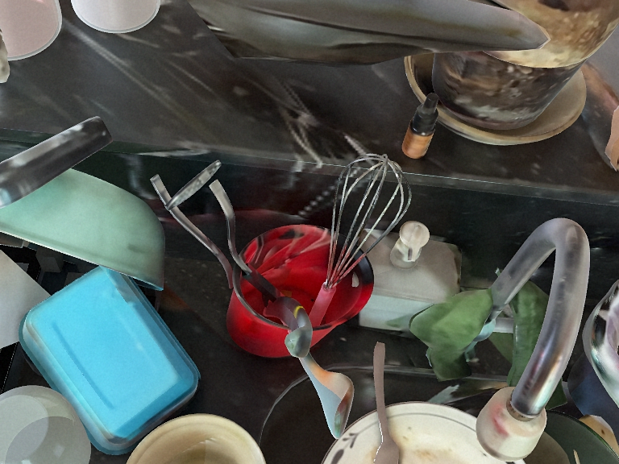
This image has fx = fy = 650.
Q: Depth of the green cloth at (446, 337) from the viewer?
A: around 75.1 centimeters
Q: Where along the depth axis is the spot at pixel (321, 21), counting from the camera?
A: around 62.7 centimeters
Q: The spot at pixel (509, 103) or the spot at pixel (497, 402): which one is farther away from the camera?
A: the spot at pixel (509, 103)
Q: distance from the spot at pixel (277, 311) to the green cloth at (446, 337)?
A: around 20.0 centimeters
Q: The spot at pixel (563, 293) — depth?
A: around 49.5 centimeters
